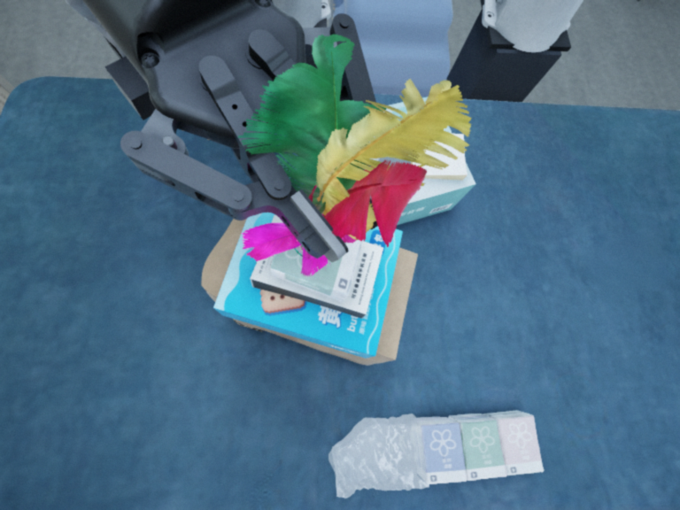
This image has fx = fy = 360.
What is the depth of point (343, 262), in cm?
31.2
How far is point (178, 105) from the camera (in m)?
0.162
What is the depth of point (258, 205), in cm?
16.8
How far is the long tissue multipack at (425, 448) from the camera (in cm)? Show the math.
Real size ≈ 28.2 cm
Edge pixels: (329, 461), (536, 435)
Size in the image = √((536 - 329)² + (461 - 435)²) = 209 px
Distance from the camera = focal length × real size / size in the image = 360 × 28.2 / 209 = 48.6 cm
